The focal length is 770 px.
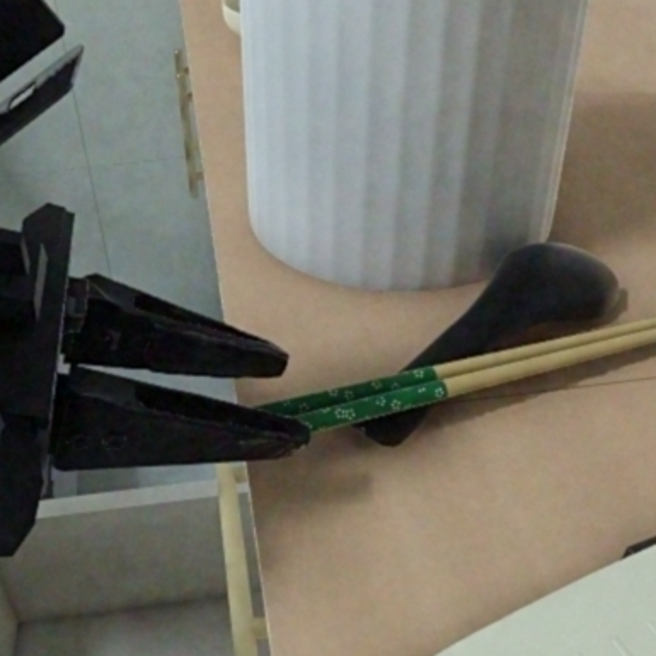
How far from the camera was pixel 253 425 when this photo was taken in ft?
0.740

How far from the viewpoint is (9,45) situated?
0.616 feet

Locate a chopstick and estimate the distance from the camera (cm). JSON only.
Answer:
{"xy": [425, 377], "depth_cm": 27.4}

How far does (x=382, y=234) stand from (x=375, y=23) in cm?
8.7

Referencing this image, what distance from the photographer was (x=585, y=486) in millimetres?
259

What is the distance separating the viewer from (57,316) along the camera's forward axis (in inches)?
7.89

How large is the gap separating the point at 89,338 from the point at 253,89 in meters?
0.151

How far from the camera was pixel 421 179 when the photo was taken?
314mm

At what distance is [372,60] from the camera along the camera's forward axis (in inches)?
11.29

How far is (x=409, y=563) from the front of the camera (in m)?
0.234

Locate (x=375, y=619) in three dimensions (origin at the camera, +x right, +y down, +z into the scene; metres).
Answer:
(0.013, 0.082, 0.219)

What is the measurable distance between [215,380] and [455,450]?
1.242 m

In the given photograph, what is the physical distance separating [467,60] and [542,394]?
0.414 feet

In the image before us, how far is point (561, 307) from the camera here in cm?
31.2

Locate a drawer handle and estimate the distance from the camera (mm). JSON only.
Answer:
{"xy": [235, 569], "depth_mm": 376}

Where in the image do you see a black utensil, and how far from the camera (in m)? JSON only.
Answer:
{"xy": [581, 276], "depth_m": 0.317}

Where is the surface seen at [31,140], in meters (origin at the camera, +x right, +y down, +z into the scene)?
(-0.522, -0.330, 1.290)
